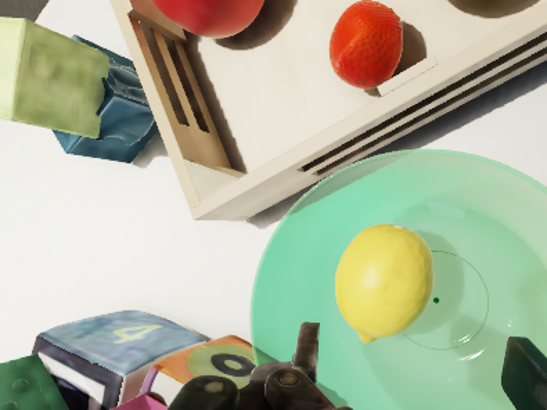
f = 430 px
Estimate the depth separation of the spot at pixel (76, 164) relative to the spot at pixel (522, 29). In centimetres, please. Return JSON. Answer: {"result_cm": 20.9}
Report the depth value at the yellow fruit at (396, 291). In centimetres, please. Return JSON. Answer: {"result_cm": 19.7}
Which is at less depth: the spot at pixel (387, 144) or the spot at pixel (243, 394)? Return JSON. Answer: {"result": "spot at pixel (243, 394)"}
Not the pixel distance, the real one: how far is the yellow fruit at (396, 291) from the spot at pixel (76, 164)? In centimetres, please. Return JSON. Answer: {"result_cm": 29.7}
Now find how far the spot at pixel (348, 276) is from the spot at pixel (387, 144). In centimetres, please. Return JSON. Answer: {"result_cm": 9.2}
